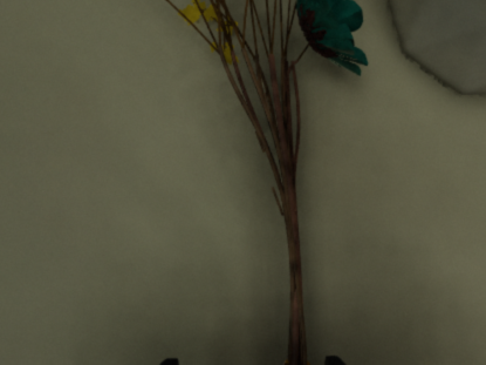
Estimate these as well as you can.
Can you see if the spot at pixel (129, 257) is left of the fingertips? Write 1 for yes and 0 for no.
1
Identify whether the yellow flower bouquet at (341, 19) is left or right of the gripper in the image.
Right
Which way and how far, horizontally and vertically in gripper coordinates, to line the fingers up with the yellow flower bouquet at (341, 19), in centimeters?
Right 2.6 cm, up 8.1 cm
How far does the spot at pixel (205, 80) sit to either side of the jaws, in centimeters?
Left 1.7 cm
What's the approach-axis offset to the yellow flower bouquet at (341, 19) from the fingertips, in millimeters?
47 mm
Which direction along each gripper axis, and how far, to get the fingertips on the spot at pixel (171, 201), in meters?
Left 0.026 m, up 0.024 m, forward 0.049 m
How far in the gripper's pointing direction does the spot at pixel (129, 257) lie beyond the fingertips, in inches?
1.5 in
